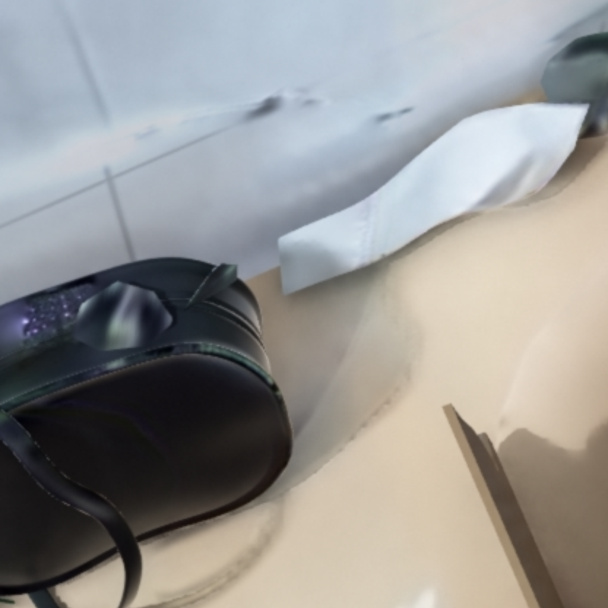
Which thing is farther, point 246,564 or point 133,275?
point 246,564

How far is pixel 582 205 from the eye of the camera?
103.0 centimetres

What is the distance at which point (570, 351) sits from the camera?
0.99 meters

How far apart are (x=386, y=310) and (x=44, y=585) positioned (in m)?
0.24

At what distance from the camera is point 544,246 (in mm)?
1020

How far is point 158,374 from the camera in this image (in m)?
0.84

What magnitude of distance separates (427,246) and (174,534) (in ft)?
0.73

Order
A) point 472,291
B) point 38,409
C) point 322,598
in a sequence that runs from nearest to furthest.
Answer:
point 38,409, point 322,598, point 472,291

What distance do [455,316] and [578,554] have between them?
153 millimetres

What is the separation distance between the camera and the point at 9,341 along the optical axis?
32.94 inches

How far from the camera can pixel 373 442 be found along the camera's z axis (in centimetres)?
97.4

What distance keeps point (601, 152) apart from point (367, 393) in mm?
203

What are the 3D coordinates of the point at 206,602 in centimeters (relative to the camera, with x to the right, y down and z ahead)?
(-5.2, 15.9, 94.0)

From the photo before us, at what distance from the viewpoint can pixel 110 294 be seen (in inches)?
33.28

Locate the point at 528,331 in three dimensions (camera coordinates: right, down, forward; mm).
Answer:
(126, 15, 998)

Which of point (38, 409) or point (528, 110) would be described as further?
point (528, 110)

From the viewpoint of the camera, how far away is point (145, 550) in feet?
3.13

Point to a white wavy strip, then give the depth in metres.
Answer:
(531, 145), 0.996 metres
